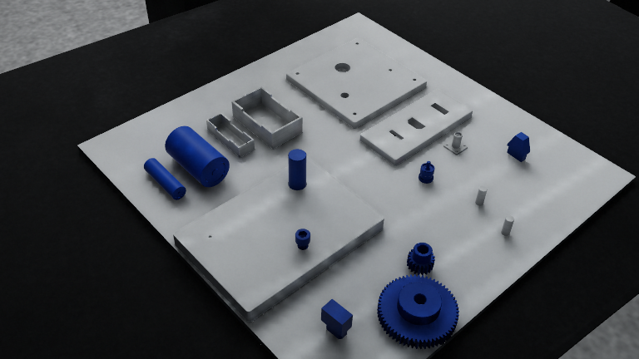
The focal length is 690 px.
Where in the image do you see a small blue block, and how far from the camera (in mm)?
(338, 319), 507 mm

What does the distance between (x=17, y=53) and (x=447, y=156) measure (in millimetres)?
1998

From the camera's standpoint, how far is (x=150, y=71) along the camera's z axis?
0.77 meters

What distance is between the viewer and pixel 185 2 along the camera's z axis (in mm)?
944

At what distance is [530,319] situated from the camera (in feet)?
1.80

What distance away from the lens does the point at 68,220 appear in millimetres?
612

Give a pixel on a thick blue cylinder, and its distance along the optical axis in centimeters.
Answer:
[205, 154], 62.0 centimeters

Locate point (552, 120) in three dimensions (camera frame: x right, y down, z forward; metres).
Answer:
(0.246, -0.063, 0.728)

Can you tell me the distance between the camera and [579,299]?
1.851 feet

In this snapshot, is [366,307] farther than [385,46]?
No

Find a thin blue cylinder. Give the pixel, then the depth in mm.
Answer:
[169, 179], 622 mm

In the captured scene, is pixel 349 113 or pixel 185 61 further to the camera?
pixel 185 61

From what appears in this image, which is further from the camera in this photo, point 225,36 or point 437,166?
point 225,36

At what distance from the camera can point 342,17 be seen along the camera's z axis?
2.828 feet

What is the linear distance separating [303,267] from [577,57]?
45.9cm

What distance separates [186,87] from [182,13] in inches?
6.02

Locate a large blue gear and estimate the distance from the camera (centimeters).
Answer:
[413,310], 52.1 centimeters

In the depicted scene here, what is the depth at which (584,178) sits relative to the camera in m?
0.66

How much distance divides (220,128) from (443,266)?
267 millimetres

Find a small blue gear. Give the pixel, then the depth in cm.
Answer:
(425, 257), 55.8 cm

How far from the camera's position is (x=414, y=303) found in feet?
1.72

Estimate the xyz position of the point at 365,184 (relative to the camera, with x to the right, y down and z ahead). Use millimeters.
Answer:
(43, 5, 644)
